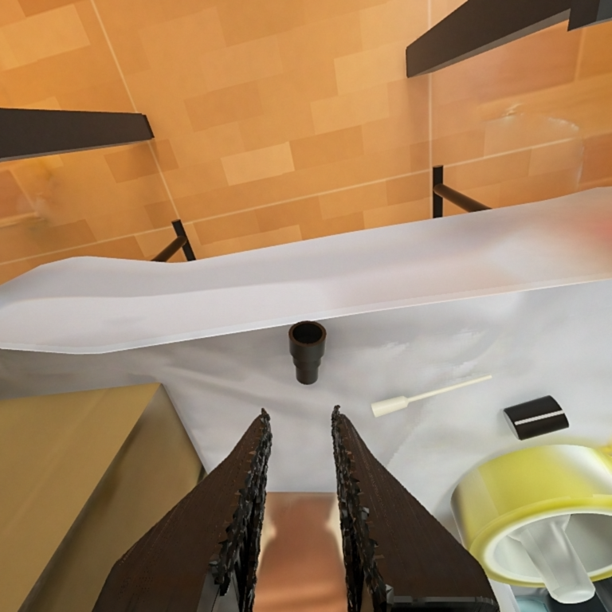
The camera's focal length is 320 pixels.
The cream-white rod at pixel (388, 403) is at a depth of 18.2cm.
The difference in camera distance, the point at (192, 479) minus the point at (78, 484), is 7.2cm.
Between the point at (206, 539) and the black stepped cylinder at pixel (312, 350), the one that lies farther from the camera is the black stepped cylinder at pixel (312, 350).
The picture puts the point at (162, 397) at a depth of 17.9cm.
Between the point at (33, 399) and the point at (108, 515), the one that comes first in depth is the point at (108, 515).
